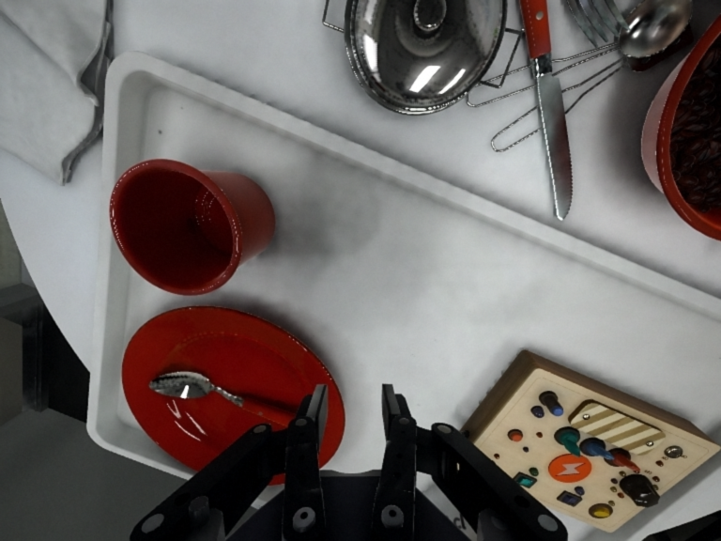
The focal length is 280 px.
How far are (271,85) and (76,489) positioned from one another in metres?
1.973

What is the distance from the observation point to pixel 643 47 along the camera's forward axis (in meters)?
0.191

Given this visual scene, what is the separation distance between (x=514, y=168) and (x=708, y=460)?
35.7 cm

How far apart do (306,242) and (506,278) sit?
18.8cm

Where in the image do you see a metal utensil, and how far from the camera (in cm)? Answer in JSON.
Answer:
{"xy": [646, 18], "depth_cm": 18.5}

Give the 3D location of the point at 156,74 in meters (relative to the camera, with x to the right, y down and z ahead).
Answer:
(-0.152, -0.145, 0.206)

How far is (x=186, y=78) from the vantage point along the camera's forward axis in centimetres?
20.5

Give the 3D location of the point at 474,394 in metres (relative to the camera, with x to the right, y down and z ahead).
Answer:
(0.123, 0.133, 0.299)

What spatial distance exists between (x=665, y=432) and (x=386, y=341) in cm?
26.8

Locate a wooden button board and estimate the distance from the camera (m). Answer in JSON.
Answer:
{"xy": [613, 468], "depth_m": 0.277}

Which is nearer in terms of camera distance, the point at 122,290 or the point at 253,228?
the point at 253,228

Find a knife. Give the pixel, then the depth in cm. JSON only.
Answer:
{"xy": [550, 103], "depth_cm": 20.8}

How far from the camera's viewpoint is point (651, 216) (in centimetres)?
23.1

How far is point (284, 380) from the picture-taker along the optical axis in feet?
1.034

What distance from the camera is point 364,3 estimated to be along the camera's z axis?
0.549 feet

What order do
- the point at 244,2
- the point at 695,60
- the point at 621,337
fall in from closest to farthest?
1. the point at 695,60
2. the point at 244,2
3. the point at 621,337

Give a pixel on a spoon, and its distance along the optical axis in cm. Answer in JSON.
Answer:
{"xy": [197, 381], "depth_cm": 32.7}

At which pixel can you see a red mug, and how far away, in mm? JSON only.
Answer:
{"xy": [206, 224], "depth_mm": 262}

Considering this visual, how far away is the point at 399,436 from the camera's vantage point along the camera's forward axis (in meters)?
0.126

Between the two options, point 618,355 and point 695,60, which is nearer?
point 695,60

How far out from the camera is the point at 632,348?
265 mm

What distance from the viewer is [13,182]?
27.8 centimetres
